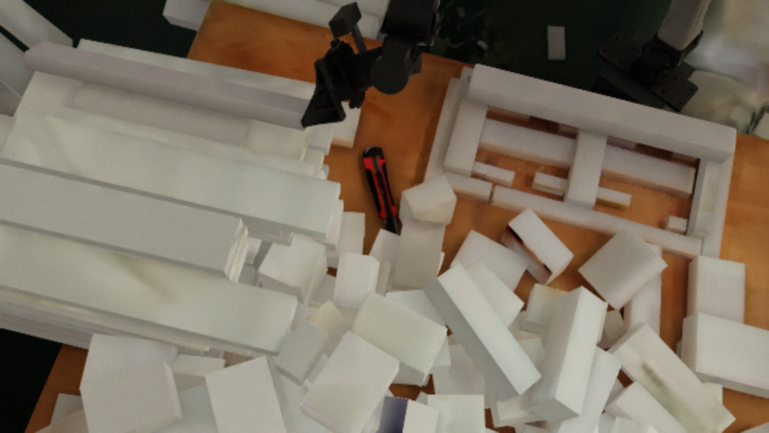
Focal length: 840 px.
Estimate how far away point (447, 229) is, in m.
1.526
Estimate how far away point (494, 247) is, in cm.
146.3
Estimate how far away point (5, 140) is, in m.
1.251
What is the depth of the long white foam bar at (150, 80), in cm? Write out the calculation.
Actual span ≈ 47.3 cm
Edge pixels: (25, 52), (303, 114)
Span in the image = √((303 − 25)² + (114 − 52)²) = 285 px
Depth = focal length × actual span ÷ span in the image = 840 × 47.3 ÷ 285 = 139.4 cm
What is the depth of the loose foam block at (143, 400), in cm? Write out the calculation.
Actual span ≈ 11.4 cm
Edge pixels: (86, 419), (176, 390)
Span in the image = √((176 − 86)² + (419 − 390)²) = 95 px
Depth = focal length × actual span ÷ span in the image = 840 × 11.4 ÷ 95 = 100.8 cm
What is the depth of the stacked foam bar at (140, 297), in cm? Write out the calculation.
Actual span ≈ 8.4 cm
Edge pixels: (134, 322), (149, 261)
Span in the image = √((149 − 134)² + (322 − 261)²) = 63 px
Depth = focal length × actual span ÷ span in the image = 840 × 8.4 ÷ 63 = 112.0 cm
